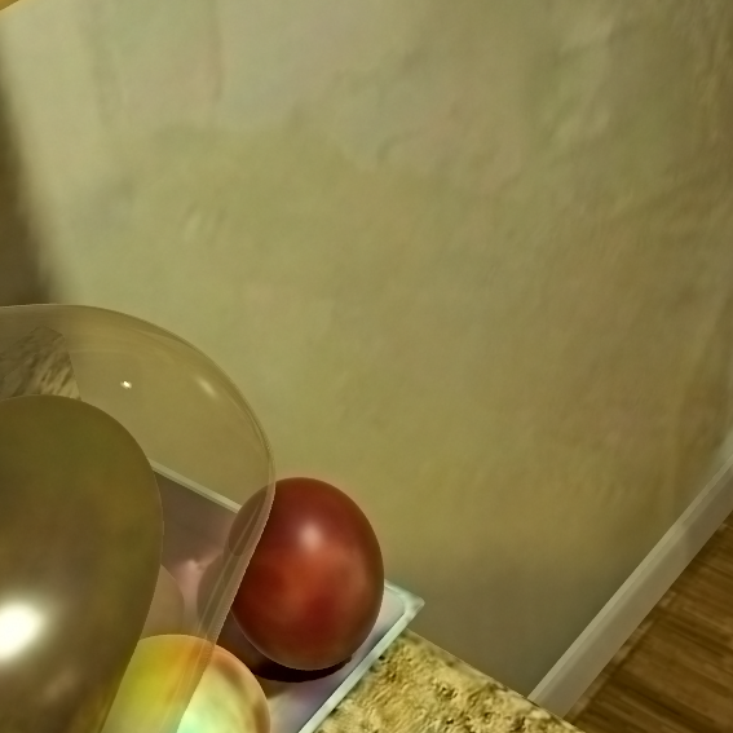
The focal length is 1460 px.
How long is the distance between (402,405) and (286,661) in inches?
21.68

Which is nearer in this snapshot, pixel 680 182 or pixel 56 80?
pixel 56 80

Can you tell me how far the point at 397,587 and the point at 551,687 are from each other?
105.5cm

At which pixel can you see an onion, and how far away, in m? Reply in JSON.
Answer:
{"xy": [230, 732], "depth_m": 0.695}

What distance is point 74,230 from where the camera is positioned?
0.90 meters

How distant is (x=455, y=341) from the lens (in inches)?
52.82

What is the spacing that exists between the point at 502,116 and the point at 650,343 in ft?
1.71

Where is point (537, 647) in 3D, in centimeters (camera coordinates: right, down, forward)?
(20.1, 33.2, 175.9)

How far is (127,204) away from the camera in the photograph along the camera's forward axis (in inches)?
36.76

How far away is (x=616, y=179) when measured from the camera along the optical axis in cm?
148.3

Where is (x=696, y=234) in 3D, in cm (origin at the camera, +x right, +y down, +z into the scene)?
(37.7, -15.2, 169.7)

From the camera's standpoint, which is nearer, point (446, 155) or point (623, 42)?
point (446, 155)

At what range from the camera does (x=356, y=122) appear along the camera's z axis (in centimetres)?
110.0

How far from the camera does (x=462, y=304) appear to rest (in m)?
1.33

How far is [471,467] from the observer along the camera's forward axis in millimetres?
1456

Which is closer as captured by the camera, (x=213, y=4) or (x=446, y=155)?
(x=213, y=4)

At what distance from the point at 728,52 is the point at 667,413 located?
1.511ft

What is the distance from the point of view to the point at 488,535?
5.062 feet
